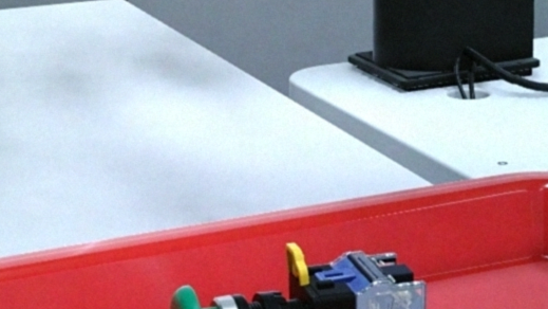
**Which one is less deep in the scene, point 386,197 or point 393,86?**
point 386,197

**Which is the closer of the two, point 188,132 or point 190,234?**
point 190,234

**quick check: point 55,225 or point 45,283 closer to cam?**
point 45,283

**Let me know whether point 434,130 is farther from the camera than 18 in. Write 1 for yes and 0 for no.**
1

